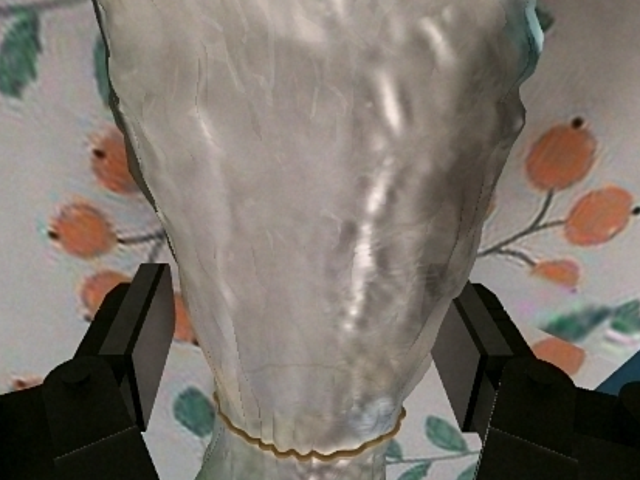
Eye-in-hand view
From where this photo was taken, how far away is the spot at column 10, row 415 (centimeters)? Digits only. 8.6
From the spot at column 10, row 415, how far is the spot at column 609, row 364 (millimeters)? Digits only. 203
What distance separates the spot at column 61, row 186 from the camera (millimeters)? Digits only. 149
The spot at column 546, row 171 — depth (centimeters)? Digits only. 16.0
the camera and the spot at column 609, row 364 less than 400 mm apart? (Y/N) Y
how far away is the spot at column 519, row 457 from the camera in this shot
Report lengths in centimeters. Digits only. 7.3
